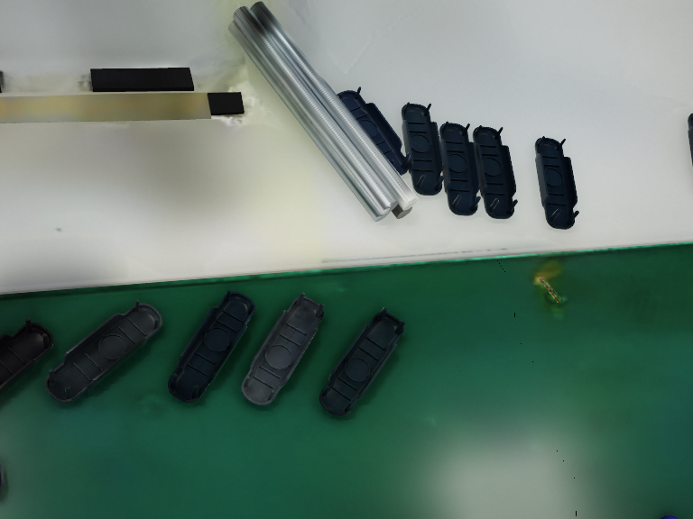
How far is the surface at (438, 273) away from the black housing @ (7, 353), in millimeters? About 318 mm, straight-line.
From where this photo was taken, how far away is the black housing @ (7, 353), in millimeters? About 593 mm.
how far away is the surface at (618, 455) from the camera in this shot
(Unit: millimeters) It's 660 mm away.
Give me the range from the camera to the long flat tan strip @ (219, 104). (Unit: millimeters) 723 mm.
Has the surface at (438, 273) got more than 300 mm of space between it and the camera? yes
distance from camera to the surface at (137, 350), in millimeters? 610 mm from the camera.
